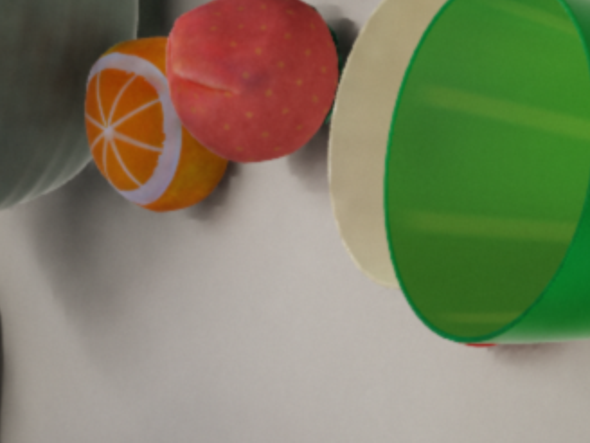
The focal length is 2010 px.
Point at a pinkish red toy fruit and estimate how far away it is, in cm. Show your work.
Pixel: (256, 42)
Edges: (169, 92), (341, 57)
Apparent size = √((341 - 169)² + (92 - 57)²) = 176 px
Actual size ≈ 5.3 cm
Distance = focal length · actual size / apparent size = 2010 · 5.3 / 176 = 60.5 cm
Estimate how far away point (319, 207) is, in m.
0.623
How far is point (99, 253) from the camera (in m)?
0.761
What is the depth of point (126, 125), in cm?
66.0
